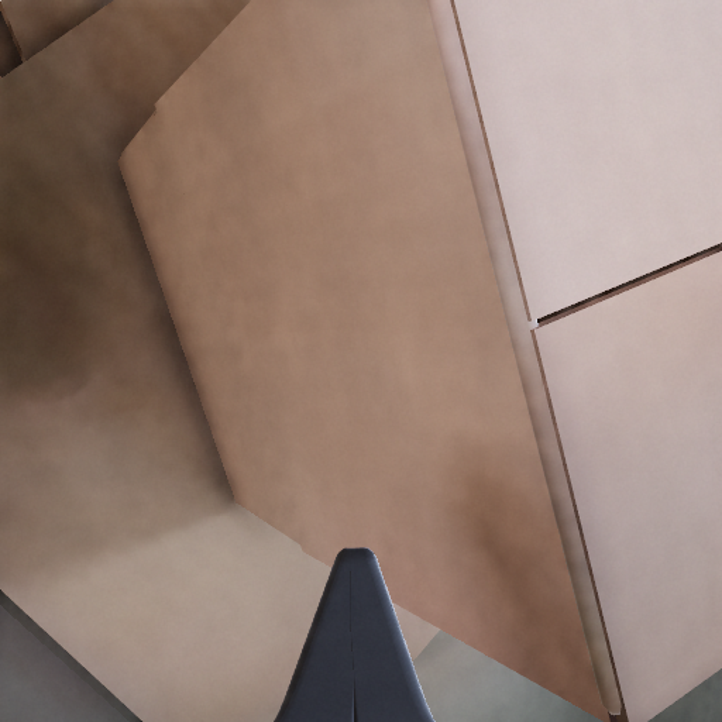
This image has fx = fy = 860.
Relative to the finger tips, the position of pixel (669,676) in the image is lower.
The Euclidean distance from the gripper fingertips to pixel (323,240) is 6.7 cm.
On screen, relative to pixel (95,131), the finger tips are lower.
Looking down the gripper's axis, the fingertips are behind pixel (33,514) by 10.4 cm.
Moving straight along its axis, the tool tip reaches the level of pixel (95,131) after 18.6 cm.
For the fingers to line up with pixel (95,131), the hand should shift 8.5 cm to the left.
